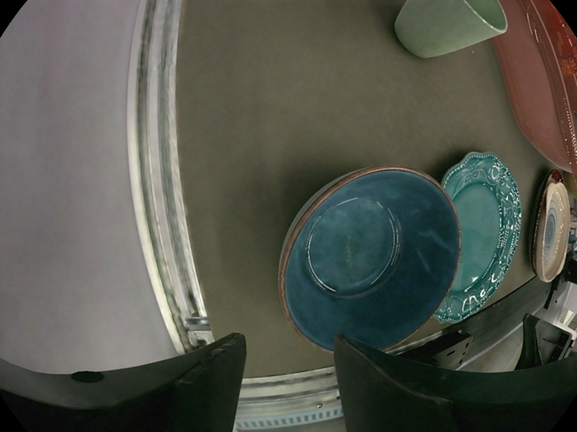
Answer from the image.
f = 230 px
distance to the surface at column 548, row 256 minus distance to the blue bowl at column 380, row 243 ... 4.3 centimetres
depth excess of the surface at column 519, row 161 over the surface at column 233, row 190 ... 3.7 centimetres
estimated 3D distance, the surface at column 519, row 161 to the blue bowl at column 380, row 243 ... 29.0 centimetres
